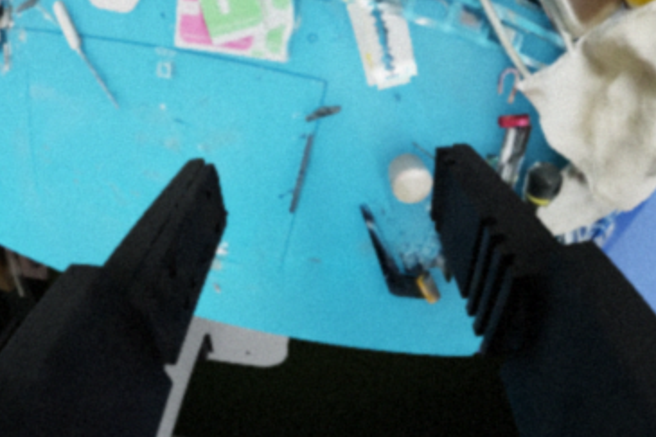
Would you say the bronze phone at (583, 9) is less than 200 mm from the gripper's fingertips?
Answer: yes
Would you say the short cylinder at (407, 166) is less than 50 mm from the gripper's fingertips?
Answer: no
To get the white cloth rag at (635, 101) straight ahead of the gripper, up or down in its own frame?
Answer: up
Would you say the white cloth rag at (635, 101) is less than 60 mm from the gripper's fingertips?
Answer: no
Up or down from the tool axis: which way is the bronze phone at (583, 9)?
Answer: up
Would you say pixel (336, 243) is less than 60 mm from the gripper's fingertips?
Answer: no
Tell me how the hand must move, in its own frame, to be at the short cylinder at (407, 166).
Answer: 35 mm to the right, 33 mm down, 77 mm forward
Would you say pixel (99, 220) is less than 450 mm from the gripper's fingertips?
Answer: yes
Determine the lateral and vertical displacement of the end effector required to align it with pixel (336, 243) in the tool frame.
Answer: 7 mm to the right, 86 mm down
